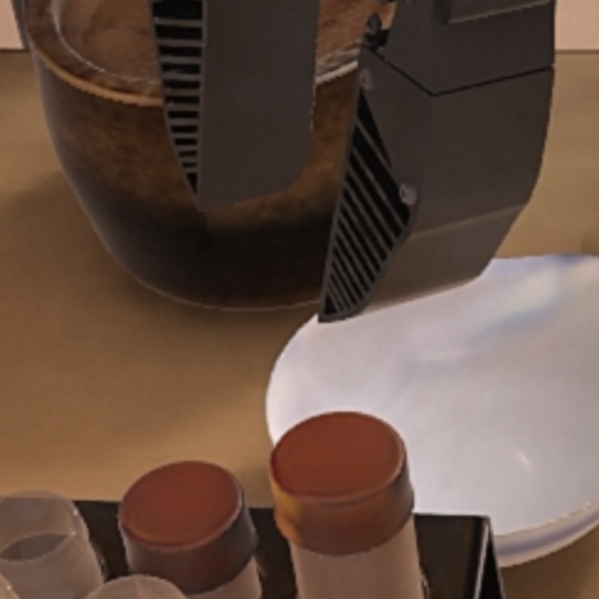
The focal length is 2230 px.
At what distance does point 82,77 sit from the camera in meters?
0.681

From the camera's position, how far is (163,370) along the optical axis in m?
0.713

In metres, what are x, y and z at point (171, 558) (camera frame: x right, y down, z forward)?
(-0.029, 0.058, 0.500)

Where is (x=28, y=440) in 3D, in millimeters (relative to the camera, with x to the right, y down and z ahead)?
(-85, 44, 696)

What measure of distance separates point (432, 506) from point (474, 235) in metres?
0.244

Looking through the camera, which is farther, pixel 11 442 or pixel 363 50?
pixel 11 442

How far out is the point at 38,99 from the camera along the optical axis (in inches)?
33.00

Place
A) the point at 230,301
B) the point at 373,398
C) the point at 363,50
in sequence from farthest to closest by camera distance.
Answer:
the point at 230,301, the point at 373,398, the point at 363,50

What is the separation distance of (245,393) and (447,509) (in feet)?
0.289

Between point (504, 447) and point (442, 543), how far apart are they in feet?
0.439

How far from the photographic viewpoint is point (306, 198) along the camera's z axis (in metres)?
0.687

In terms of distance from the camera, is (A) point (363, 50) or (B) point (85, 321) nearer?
(A) point (363, 50)

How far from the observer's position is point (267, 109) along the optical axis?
460 millimetres

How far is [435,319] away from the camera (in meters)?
0.679

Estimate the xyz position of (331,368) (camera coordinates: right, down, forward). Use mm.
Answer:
(10, 21, 668)

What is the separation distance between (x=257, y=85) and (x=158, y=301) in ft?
0.950

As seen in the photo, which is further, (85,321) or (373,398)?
(85,321)

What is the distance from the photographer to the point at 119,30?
0.724 m

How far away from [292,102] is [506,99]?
0.081 m

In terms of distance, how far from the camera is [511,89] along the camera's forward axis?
0.392 meters

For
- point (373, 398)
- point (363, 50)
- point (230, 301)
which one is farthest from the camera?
point (230, 301)

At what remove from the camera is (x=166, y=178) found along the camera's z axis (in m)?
0.685

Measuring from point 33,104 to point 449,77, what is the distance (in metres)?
0.472
